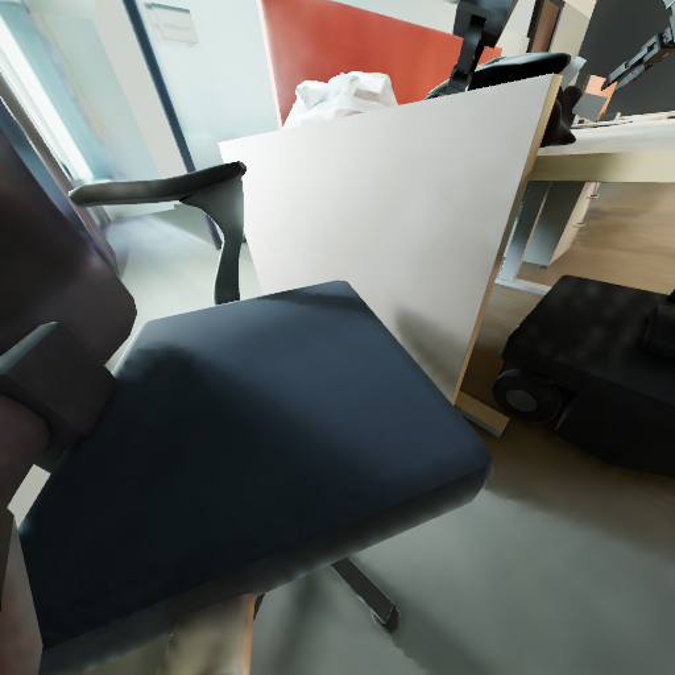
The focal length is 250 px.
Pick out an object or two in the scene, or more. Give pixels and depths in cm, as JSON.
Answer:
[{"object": "office chair", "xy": [174, 464], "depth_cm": 22.2}]

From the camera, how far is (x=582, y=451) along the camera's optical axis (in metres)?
0.727

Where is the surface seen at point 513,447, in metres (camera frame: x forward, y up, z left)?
(0.752, -0.335, -0.535)

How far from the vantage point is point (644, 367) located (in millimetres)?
593

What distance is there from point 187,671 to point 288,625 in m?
0.553

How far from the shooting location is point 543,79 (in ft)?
0.775

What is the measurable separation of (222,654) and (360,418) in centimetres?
17.0

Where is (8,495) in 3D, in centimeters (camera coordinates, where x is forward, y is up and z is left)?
(19.2, -12.2, 25.6)

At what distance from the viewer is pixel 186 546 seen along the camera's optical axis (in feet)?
0.570

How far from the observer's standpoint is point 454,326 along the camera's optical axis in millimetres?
435

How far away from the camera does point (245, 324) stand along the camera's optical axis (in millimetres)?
396

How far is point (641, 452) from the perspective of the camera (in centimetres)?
60.6

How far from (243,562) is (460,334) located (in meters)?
0.417

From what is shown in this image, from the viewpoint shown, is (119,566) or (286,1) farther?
(286,1)

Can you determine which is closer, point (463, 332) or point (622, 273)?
point (463, 332)

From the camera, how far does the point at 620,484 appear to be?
2.144ft

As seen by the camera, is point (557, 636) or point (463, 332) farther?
point (557, 636)

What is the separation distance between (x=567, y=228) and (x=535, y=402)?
142.2 cm
